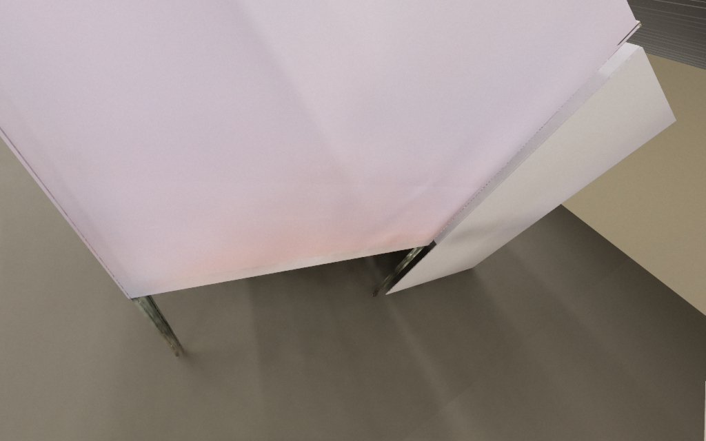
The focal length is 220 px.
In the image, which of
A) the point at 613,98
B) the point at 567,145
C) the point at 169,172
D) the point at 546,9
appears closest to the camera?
the point at 169,172

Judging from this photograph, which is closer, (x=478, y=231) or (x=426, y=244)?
(x=426, y=244)

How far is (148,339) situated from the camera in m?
1.076

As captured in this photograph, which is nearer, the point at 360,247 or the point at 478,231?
the point at 360,247

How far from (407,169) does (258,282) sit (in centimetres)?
127.0

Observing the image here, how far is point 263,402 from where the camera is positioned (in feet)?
3.509

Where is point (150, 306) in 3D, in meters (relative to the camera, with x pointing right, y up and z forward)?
(-0.642, -0.274, 0.682)

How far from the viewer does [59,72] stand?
10.25 inches

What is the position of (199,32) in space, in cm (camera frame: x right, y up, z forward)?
(-20.0, 24.5, 28.0)

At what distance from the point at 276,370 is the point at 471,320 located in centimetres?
162.6

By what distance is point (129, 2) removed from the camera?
0.243 m

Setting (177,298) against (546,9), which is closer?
(546,9)

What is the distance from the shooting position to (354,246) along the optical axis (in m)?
0.901

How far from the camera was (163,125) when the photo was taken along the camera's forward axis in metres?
0.339

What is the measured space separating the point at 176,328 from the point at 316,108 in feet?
4.528

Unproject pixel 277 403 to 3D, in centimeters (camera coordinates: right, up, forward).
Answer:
(-38.1, -92.3, 108.5)

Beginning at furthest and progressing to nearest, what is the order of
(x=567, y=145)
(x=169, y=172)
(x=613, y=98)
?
(x=567, y=145) > (x=613, y=98) > (x=169, y=172)

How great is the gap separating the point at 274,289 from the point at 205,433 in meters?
0.708

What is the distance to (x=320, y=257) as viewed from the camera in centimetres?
85.8

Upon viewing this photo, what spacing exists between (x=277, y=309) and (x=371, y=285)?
0.738m

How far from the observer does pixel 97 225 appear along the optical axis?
41.8 centimetres

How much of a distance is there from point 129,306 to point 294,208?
125.0 cm

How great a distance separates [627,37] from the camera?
591 mm
